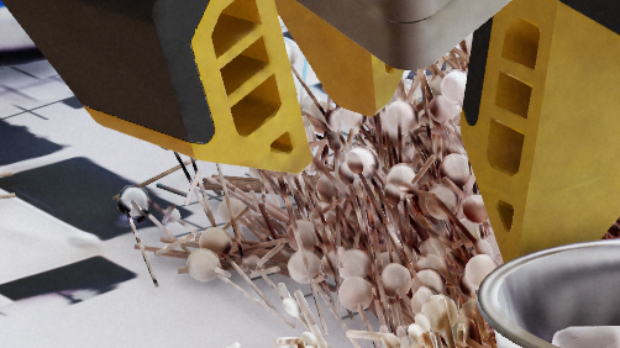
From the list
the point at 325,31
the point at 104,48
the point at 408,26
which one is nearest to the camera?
the point at 408,26

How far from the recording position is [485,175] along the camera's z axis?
61.1 cm

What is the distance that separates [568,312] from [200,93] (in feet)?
0.444

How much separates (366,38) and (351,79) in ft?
0.338

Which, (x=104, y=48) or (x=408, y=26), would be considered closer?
(x=408, y=26)

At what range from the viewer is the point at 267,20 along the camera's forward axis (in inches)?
20.00

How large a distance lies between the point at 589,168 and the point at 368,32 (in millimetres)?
175

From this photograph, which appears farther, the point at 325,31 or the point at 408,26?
the point at 325,31

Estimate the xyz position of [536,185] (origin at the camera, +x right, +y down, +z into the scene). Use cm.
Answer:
(4.8, 0.3, 60.2)

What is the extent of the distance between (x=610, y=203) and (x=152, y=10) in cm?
16.5

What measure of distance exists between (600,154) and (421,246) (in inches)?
8.75

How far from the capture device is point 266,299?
0.844 m

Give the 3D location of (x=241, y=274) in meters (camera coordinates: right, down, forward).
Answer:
(-0.021, 0.031, 0.857)

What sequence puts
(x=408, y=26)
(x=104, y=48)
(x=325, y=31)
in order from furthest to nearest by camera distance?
(x=325, y=31), (x=104, y=48), (x=408, y=26)

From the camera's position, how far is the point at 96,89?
526 millimetres

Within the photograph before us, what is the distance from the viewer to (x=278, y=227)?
896 mm

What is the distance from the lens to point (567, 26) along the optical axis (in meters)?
0.595

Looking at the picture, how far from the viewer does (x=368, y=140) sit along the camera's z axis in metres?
0.857

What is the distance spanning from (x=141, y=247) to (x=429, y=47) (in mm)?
445

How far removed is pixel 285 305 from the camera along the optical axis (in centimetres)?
78.0

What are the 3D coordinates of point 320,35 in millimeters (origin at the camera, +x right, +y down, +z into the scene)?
(2, -27, 549)

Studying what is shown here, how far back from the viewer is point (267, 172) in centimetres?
85.6
